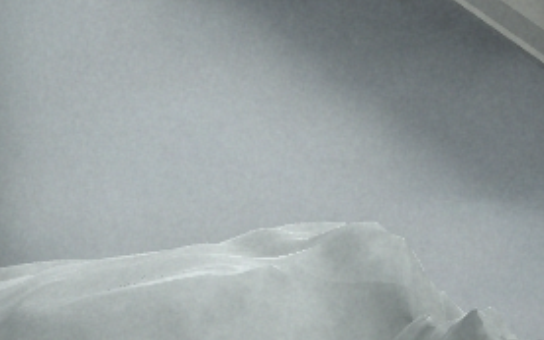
**Question:** what depth is the surface at <244, 111> at
(Unit: mm) Format: JSON
**Answer:** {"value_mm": 682}

**Question:** How do the surface at <140, 327> and the surface at <105, 150> compare, which is closer to the camera? Format: JSON
**Answer:** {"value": "surface at <140, 327>"}

**Question:** Which is farther away in this picture, the surface at <50, 201> or the surface at <352, 278>? Format: JSON
**Answer:** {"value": "surface at <50, 201>"}

